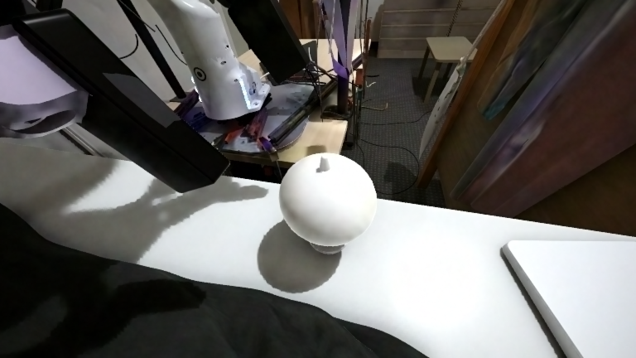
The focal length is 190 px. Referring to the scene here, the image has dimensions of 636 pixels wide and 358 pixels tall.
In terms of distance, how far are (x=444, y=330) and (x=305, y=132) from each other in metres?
0.52

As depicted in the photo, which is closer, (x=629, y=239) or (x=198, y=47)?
(x=629, y=239)

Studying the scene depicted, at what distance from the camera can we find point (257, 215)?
0.465ft

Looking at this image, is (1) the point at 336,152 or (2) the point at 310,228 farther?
(1) the point at 336,152

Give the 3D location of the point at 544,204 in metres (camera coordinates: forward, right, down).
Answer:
(0.424, 0.500, 0.056)

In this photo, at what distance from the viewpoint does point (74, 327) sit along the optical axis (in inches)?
3.36

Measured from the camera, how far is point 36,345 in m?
0.09

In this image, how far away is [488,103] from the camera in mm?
645

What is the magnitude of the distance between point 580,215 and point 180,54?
174.9 cm

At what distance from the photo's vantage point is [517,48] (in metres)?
0.55

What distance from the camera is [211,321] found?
0.275ft

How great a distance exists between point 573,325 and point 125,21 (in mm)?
1517

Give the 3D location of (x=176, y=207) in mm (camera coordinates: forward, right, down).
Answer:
(152, -112, 23)

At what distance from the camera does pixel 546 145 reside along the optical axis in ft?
1.37

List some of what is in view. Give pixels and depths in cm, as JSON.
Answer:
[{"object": "small white round figurine", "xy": [333, 206], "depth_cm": 7.6}]

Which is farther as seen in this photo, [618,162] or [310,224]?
[618,162]

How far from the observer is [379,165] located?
147.2cm

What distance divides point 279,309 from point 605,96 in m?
0.59
